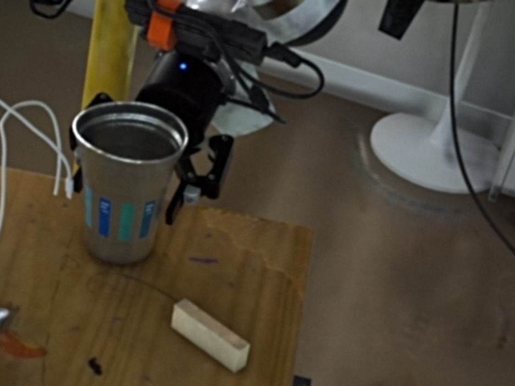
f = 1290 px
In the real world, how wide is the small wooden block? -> 1.1 in
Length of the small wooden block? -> 3.1 in
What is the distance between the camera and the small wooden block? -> 43.1 in
